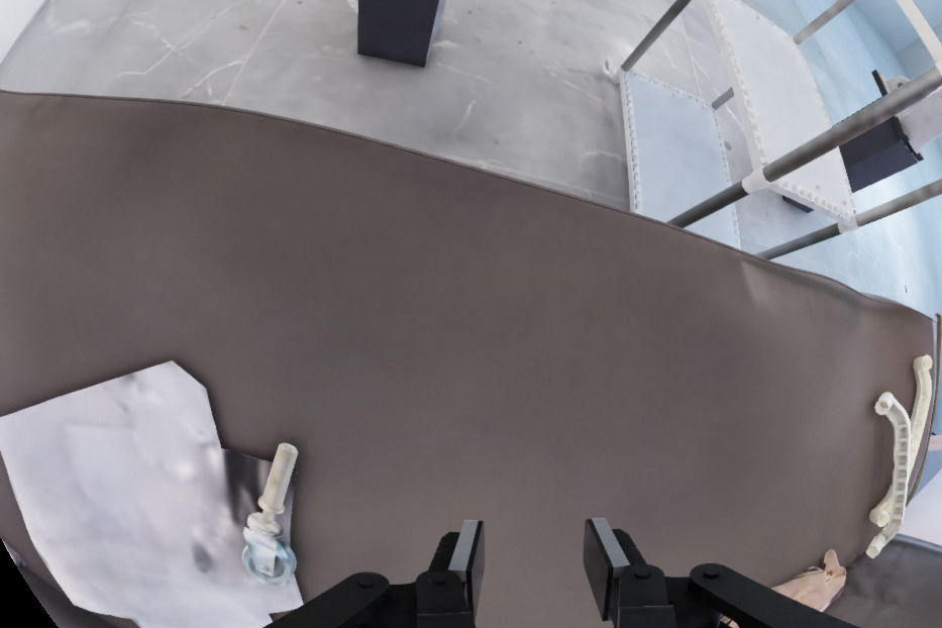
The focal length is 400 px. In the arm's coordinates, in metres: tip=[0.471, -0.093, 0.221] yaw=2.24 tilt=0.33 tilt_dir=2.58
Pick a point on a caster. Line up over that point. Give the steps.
Caster: at (264, 549)
Going straight down, the gripper lands at: (457, 461)
Offset right in the image ≈ -0.139 m
Offset up in the image ≈ -0.068 m
Image right, in the arm's axes = (cos(yaw), sin(yaw)) = (cos(2.24), sin(2.24)) = (-0.620, 0.784)
Image up, in the arm's axes = (-sin(yaw), cos(yaw)) = (-0.784, -0.620)
Move = offset right × image right + offset up × image up = -0.139 × (-0.620, 0.784) + (-0.068) × (-0.784, -0.620) = (0.139, -0.067) m
Goal = tip + move = (0.471, -0.093) + (0.139, -0.067) = (0.610, -0.160) m
Distance to move = √(0.139² + (-0.067)²) = 0.154 m
Lined up to begin with (within 0.02 m)? 0.154 ≥ 0.02, so no
